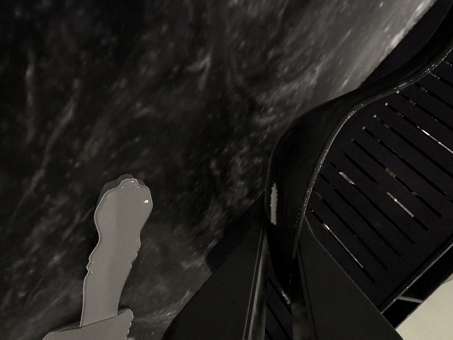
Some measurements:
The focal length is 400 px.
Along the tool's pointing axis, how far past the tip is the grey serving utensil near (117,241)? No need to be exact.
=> 3 cm
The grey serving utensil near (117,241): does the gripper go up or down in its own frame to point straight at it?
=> down
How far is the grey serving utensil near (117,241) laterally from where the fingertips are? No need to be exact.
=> left: 8 cm
